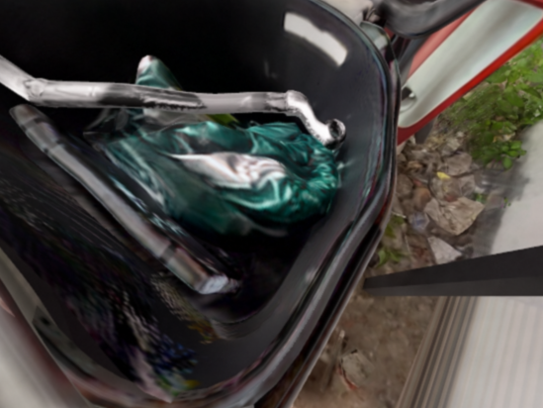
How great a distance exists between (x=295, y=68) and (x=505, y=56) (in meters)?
0.396

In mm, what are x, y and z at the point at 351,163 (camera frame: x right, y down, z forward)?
(56, -27, 142)

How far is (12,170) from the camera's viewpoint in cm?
10.3

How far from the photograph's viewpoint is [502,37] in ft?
1.051

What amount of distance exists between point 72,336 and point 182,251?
44mm

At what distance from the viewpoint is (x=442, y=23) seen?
14.4 cm

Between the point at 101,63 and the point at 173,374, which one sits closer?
the point at 173,374

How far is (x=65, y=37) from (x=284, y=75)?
6.62 inches

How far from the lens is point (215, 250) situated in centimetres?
14.0

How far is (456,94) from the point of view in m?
0.382

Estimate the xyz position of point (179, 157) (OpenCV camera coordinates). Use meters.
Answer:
(-0.052, -0.026, 0.119)

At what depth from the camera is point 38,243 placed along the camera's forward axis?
7.1 cm

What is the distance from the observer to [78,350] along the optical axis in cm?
5.7

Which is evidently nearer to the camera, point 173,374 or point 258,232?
point 173,374

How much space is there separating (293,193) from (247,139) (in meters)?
0.054

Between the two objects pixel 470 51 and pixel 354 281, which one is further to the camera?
pixel 470 51

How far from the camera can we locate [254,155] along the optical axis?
13.7cm
